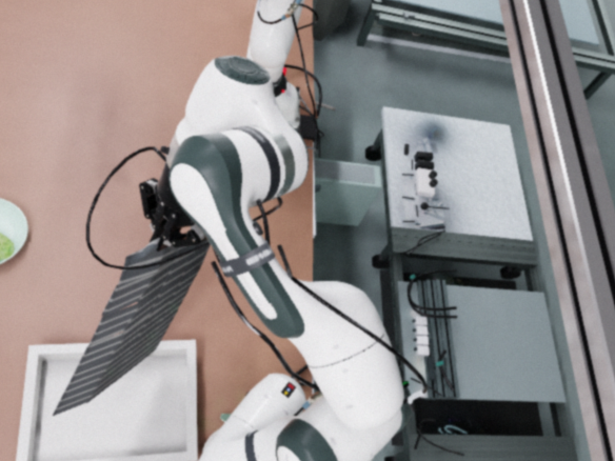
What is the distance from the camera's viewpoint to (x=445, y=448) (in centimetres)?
200.8

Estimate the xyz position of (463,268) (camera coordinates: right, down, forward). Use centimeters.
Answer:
(71.8, 17.6, 270.7)

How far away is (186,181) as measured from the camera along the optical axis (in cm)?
65.5

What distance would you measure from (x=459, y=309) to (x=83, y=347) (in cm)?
143.5

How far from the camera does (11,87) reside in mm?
1752

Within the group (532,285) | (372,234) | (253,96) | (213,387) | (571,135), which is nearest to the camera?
(571,135)

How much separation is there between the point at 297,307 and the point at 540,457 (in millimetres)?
1796

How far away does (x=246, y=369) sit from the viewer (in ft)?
4.98

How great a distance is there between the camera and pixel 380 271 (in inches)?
99.54

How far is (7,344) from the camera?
142.8cm

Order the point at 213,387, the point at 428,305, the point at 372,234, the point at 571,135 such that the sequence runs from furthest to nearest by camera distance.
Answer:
1. the point at 372,234
2. the point at 428,305
3. the point at 213,387
4. the point at 571,135

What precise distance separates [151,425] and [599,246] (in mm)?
1216

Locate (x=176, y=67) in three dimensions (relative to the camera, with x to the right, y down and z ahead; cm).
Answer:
(-41.6, -51.7, 191.6)

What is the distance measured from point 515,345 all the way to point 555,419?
0.31 m

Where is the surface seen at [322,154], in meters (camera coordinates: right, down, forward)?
(0.073, -0.363, 2.835)

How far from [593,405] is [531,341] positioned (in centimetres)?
205.3

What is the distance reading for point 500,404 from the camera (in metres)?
2.36

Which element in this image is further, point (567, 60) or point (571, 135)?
point (567, 60)

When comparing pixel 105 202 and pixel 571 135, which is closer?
pixel 571 135

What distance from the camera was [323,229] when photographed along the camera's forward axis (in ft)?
8.67

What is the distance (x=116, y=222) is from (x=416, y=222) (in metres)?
1.27

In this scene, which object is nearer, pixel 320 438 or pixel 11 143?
pixel 320 438

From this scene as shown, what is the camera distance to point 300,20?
213.6 cm
